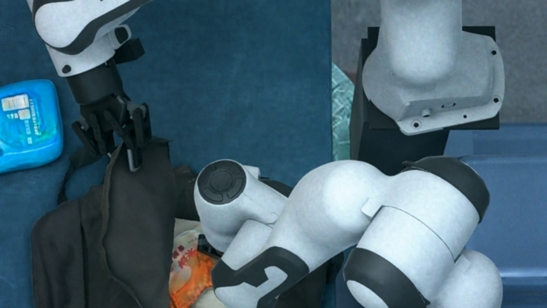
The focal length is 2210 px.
### I want to know how far the spot at pixel <135, 200> is from the camera. (in metres)
It's 3.21 m away.

### Compared with the spot at pixel <84, 113>, is the spot at pixel <394, 270> closer to the camera? Return a boolean.
true

### If I'm looking through this camera, how far away is the spot at pixel <179, 174> (metres)?
Roughly 3.43 m from the viewpoint.

### How far is the spot at pixel <291, 227> from where the picture was taken (metres)?
About 2.85 m from the camera.

